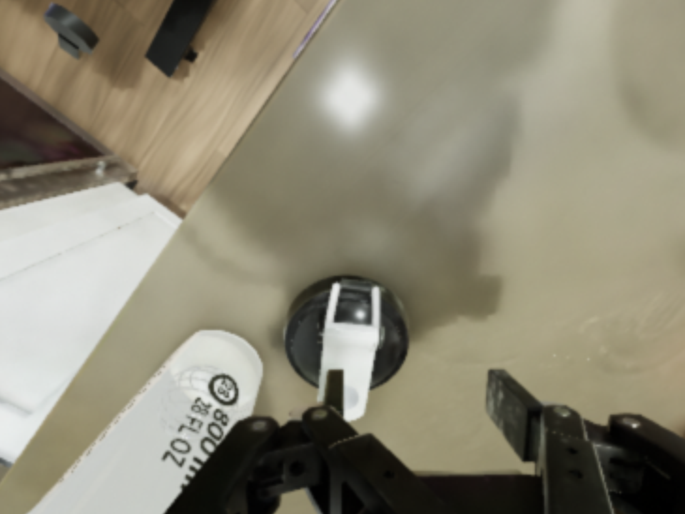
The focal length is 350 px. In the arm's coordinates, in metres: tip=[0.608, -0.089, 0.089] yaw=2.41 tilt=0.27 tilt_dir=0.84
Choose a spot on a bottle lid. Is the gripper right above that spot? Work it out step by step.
Bottle lid: at (365, 342)
Spot straight below the gripper: (390, 294)
Error right in the image ≈ -0.020 m
Error up in the image ≈ -0.014 m
Image right, in the arm's axes = (cos(yaw), sin(yaw)) = (cos(2.41), sin(2.41)) = (-0.744, 0.668)
Image up, in the arm's axes = (-sin(yaw), cos(yaw)) = (-0.668, -0.744)
Move = error right × image right + error up × image up = -0.020 × (-0.744, 0.668) + (-0.014) × (-0.668, -0.744) = (0.024, -0.003) m
Target = tip + move = (0.608, -0.089) + (0.024, -0.003) = (0.632, -0.092) m
Length of the move = √(0.024² + (-0.003)²) = 0.024 m
Lined up (within 0.02 m)? 0.024 ≥ 0.02, so no
